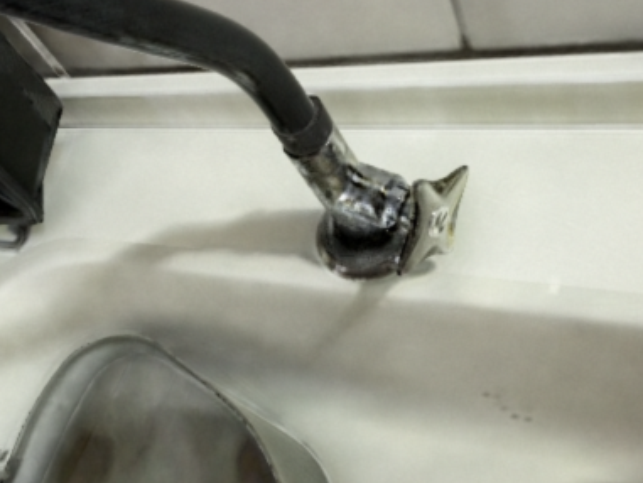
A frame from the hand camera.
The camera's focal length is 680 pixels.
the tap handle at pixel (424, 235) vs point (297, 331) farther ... Point (297, 331).
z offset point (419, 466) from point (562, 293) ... 7.9 centimeters.
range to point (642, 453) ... 30.1 centimeters.
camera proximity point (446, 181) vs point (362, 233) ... Point (446, 181).
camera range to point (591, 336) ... 26.8 centimeters.
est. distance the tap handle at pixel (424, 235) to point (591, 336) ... 7.8 centimeters.
